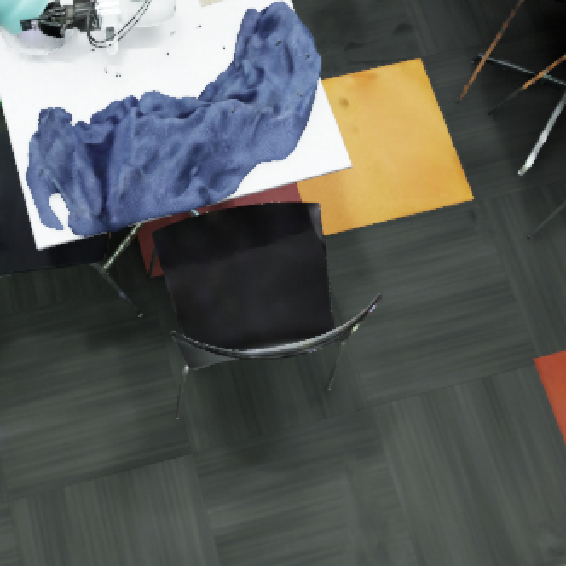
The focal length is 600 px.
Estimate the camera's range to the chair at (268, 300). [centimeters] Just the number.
166
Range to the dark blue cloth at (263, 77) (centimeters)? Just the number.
145
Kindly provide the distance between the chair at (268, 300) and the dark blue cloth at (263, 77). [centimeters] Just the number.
56
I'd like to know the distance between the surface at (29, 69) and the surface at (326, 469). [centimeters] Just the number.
146
